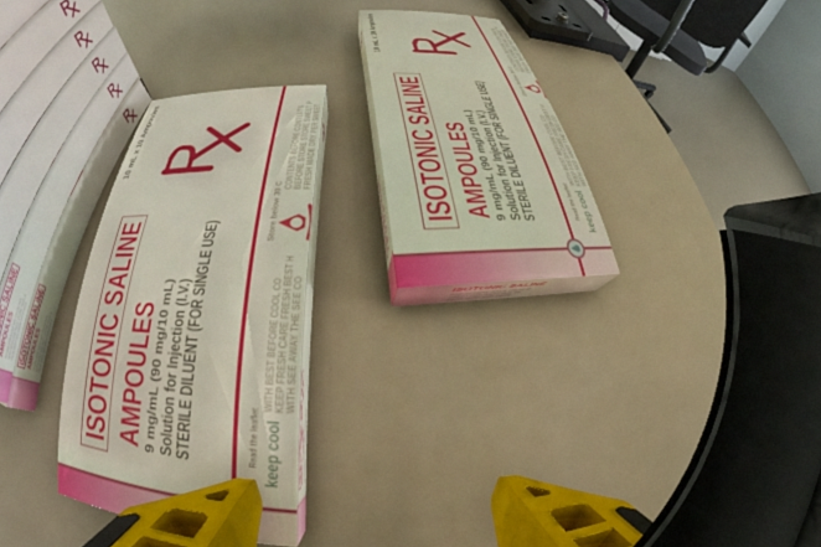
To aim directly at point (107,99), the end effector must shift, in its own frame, up.
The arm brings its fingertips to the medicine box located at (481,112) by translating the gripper 6 cm right, 11 cm up and 14 cm forward.
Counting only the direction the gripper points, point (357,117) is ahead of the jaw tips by 17 cm.
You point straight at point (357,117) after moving 1 cm left and 11 cm up.
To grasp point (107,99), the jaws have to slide left.
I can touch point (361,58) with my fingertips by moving 1 cm left, 15 cm up and 22 cm forward.
